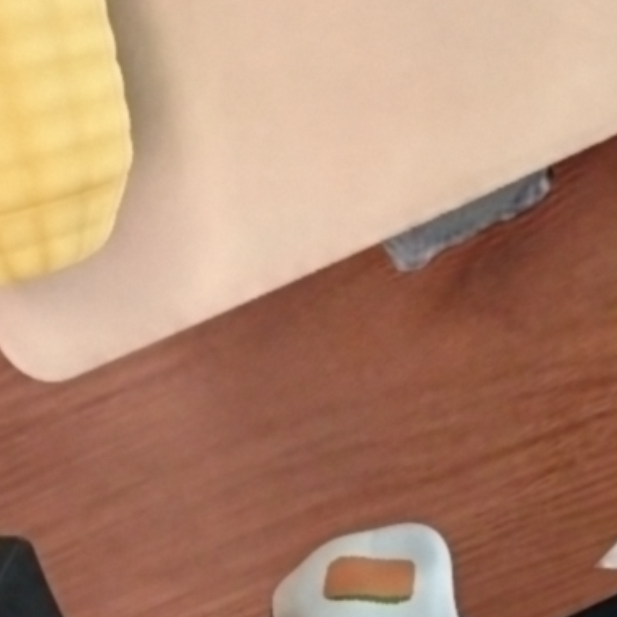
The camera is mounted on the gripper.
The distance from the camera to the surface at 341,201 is 124 millimeters.
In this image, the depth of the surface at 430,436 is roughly 254 millimeters.
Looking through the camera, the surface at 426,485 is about 260 millimeters away.
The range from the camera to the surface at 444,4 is 112 millimeters.
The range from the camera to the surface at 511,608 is 275 millimeters.
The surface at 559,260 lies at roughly 232 millimeters from the camera.
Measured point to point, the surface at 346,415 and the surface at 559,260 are 75 millimeters apart.
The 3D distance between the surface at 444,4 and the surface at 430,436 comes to 162 millimeters.
